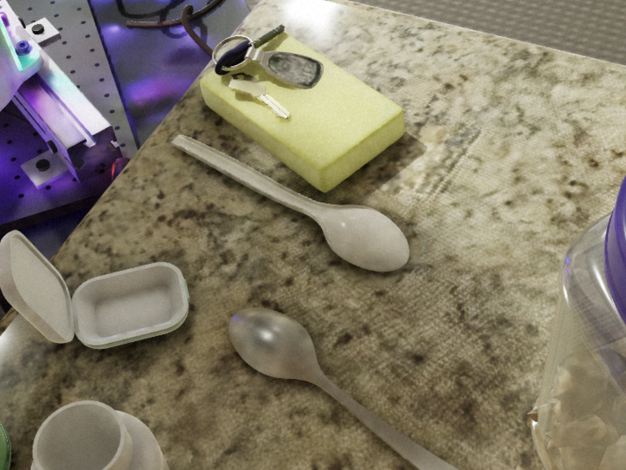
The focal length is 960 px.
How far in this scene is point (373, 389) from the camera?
47.0 cm

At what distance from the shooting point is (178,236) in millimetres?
544

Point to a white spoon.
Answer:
(372,240)

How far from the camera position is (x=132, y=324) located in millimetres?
504

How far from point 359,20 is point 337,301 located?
0.766 feet

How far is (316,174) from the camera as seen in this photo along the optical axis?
54.5 cm

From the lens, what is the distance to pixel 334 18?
25.82 inches

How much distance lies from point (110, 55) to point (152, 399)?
0.616 meters

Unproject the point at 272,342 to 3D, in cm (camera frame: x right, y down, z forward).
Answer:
(-2.0, 5.4, 47.8)

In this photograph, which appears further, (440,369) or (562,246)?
(562,246)

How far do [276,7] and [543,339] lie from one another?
1.037ft

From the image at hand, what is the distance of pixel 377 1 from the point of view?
7.293ft

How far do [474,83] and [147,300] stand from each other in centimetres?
24.7

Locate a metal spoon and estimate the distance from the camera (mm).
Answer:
(292, 354), 476 mm

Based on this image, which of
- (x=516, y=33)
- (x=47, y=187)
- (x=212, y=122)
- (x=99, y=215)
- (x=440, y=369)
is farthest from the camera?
(x=516, y=33)

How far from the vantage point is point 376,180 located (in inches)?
21.96

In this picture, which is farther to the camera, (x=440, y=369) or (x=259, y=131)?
(x=259, y=131)

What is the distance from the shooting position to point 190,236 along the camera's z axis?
0.543 meters

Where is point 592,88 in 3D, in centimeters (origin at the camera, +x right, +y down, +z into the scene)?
(17.2, -9.0, 59.1)
